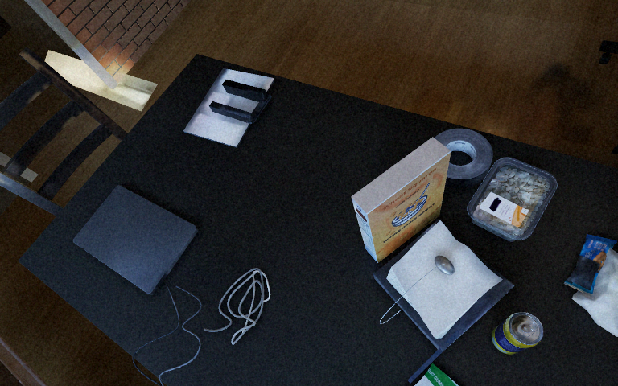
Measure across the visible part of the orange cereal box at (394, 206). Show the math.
Physical size ≈ 22.0 cm
Edge pixels: (361, 232), (448, 165)
Size in the image = sqrt((448 - 361)^2 + (232 - 165)^2) = 110 px
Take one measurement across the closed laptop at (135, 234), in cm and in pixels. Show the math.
Physical size ≈ 21.6 cm
Edge pixels: (112, 269), (156, 204)
Size in the image = sqrt((156 - 112)^2 + (269 - 204)^2) = 78 px
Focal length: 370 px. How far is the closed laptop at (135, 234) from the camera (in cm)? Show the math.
Distance = focal length * physical size / size in the image = 370 * 21.6 / 78 = 102.5 cm
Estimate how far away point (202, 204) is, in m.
1.097
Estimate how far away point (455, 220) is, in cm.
90.2
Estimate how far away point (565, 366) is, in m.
0.716
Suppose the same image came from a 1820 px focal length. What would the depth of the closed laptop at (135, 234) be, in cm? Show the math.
Distance = focal length * physical size / size in the image = 1820 * 21.6 / 78 = 504.0 cm
